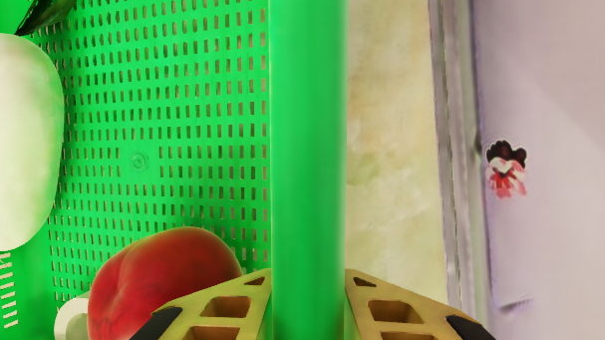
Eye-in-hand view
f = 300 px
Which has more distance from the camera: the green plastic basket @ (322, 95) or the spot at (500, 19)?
the spot at (500, 19)

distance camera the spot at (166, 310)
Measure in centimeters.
6 centimeters

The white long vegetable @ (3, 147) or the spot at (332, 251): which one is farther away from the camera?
the white long vegetable @ (3, 147)

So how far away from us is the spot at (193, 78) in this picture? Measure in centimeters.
17 centimeters

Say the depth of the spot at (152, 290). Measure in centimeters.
11 centimeters

